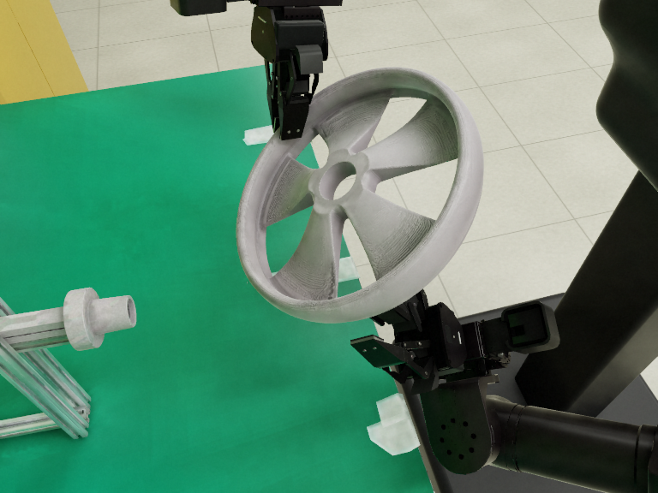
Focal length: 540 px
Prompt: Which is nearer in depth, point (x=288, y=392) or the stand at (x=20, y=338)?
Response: The stand at (x=20, y=338)

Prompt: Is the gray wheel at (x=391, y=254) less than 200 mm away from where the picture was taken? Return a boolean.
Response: False

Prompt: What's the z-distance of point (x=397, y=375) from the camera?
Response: About 572 mm

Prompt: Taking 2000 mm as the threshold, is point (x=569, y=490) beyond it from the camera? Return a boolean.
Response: False

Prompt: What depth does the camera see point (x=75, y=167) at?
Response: About 1113 mm

